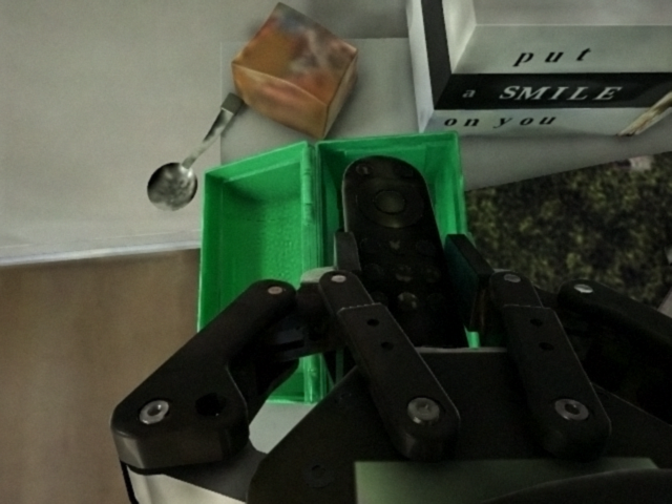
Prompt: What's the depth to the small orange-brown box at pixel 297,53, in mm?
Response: approximately 280 millimetres

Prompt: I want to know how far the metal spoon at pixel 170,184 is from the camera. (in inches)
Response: approximately 11.2 inches

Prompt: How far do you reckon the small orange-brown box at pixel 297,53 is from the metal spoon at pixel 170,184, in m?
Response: approximately 0.121 metres

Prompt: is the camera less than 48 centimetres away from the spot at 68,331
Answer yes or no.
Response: no

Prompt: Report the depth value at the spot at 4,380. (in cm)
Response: approximately 81.5 centimetres

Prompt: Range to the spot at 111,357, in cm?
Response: approximately 83.5 centimetres

